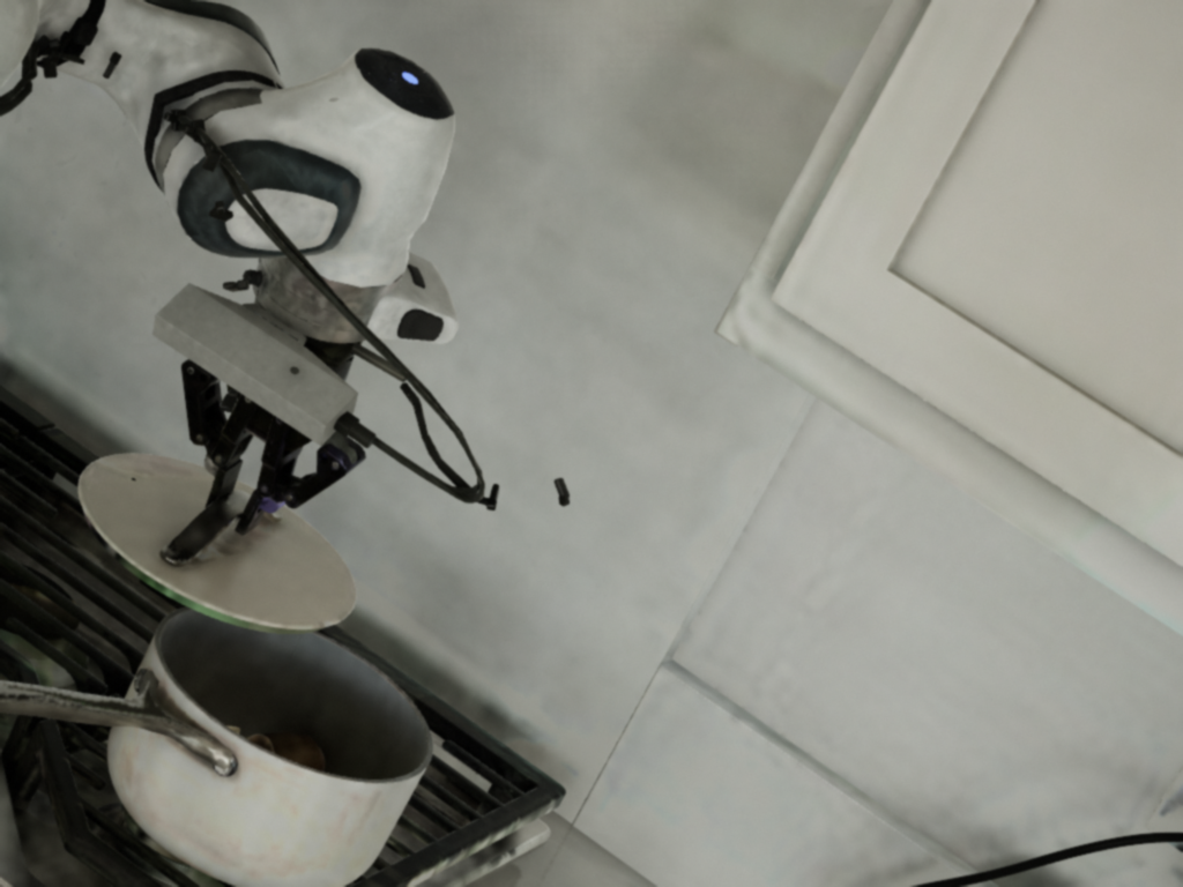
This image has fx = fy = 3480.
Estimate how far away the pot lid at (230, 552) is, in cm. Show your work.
Real size ≈ 20.1 cm
Edges: (79, 477), (351, 612)
Apparent size = sqrt((351 - 79)^2 + (612 - 477)^2) = 304 px
Depth = focal length * real size / apparent size = 3480 * 20.1 / 304 = 230.1 cm
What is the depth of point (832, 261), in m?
2.210
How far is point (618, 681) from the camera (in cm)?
265.0
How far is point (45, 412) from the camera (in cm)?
283.8
